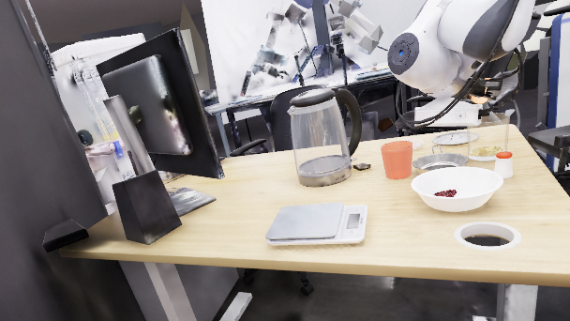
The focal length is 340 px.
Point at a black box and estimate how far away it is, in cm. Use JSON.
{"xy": [138, 198], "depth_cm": 86.8}
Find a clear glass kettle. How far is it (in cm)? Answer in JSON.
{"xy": [317, 145], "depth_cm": 91.1}
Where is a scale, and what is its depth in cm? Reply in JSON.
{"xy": [343, 231], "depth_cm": 68.0}
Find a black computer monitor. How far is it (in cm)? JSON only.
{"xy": [172, 108], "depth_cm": 87.6}
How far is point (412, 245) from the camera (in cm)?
61.2
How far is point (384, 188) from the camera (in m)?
0.850
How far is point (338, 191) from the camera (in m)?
0.903
